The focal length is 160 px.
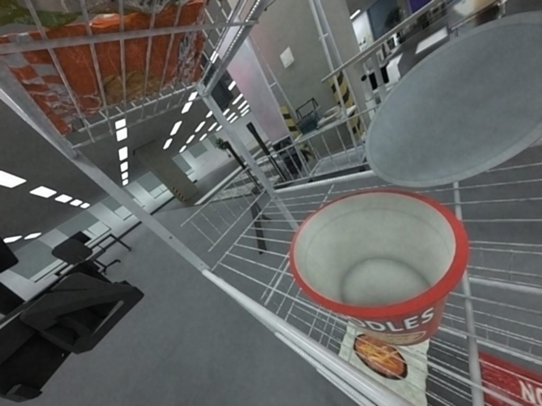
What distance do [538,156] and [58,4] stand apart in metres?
1.434

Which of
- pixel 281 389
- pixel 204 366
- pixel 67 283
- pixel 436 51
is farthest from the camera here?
pixel 204 366

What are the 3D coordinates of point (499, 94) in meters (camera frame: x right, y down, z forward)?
(0.112, -0.053, 0.080)

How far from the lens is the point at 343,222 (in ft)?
0.485

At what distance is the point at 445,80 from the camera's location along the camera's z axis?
0.101m

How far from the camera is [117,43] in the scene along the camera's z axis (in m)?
0.145

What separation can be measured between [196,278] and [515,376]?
5.577ft

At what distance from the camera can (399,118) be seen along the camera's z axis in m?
0.123

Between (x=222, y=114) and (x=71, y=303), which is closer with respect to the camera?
(x=71, y=303)

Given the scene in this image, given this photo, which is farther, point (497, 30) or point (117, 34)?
point (117, 34)

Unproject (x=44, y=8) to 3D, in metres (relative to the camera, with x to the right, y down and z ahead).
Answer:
(-0.131, -0.113, 0.095)

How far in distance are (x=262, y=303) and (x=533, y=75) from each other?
3.433 feet

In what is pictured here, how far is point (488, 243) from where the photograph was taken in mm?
123

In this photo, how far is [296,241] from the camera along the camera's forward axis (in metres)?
0.131

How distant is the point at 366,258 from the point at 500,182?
1080mm

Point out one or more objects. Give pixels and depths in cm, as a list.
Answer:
- teal basket [313, 116]: 146.2 cm
- white wire rack [9, 94]: 10.6 cm

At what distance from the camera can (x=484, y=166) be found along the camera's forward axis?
80 millimetres

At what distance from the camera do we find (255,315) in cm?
38.5
